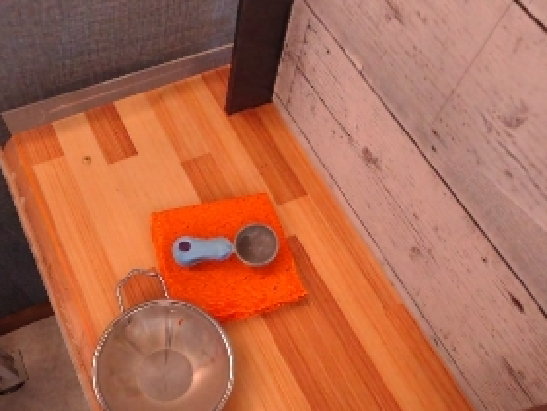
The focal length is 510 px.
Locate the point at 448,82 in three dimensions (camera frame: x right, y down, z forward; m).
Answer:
(0.091, -0.064, 0.300)

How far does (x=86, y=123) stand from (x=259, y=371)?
273 millimetres

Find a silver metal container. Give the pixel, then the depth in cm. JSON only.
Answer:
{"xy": [156, 380], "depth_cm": 34.8}

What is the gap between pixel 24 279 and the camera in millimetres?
757

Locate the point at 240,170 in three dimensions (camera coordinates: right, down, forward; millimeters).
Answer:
(-32, -30, 455)

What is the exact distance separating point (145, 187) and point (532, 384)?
313 millimetres

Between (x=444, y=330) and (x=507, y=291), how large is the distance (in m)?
0.078

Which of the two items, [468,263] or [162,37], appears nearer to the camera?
[468,263]

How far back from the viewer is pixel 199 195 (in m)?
0.435

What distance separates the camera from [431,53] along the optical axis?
304 millimetres

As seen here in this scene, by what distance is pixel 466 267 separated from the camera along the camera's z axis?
335 millimetres

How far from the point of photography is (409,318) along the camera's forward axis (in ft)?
1.332

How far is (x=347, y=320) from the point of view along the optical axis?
0.397m

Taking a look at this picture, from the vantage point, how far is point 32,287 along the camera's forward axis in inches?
30.90

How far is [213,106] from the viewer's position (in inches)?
19.21

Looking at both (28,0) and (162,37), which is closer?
(28,0)

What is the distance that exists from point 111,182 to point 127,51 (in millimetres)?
186

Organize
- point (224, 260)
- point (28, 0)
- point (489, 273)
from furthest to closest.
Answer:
1. point (28, 0)
2. point (224, 260)
3. point (489, 273)
